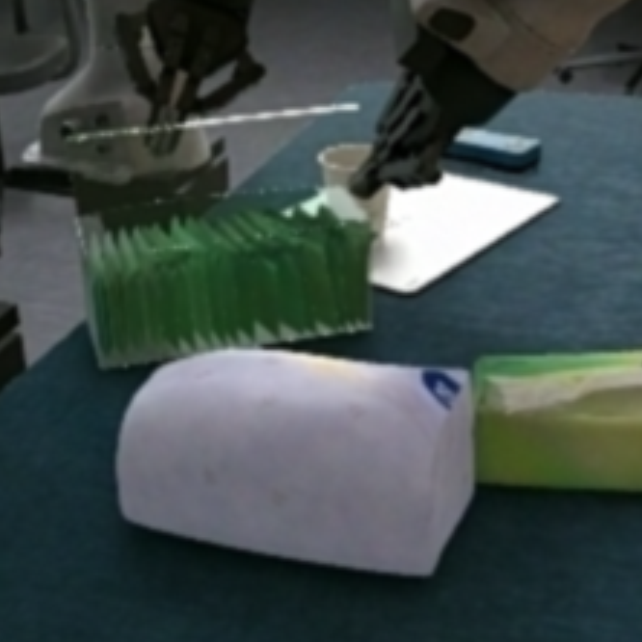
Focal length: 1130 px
<question>how about the spot at pixel [287, 521], is it farther than 30 cm from the camera
True or false?</question>
<answer>true</answer>
<question>What is the distance between the camera and the lavender tissue pack at pixel [279, 414]? A rough figure will do. Tell me briefly.</question>
<answer>That's 65 cm.</answer>
<question>Can you tell how far the yellow green tissue pack at pixel [617, 441] is from the camera? A rough figure will do. Tell me briefly.</question>
<answer>73 cm.</answer>
<question>Camera-wise, the spot at pixel [386, 160] or the spot at pixel [305, 524], which is closer? Tell me briefly.</question>
<answer>Going with the spot at pixel [305, 524].</answer>
<question>Give me the depth of the spot at pixel [620, 108]. A rough figure will do. Tell me briefly.</question>
<answer>Approximately 154 cm.</answer>
<question>The spot at pixel [521, 270]: less than 230 cm from camera? True or false?</question>
<answer>true</answer>
<question>Estimate the camera's range to the spot at pixel [452, 287]. A rough figure will do. Tell me briefly.</question>
<answer>Somewhere near 104 cm.</answer>
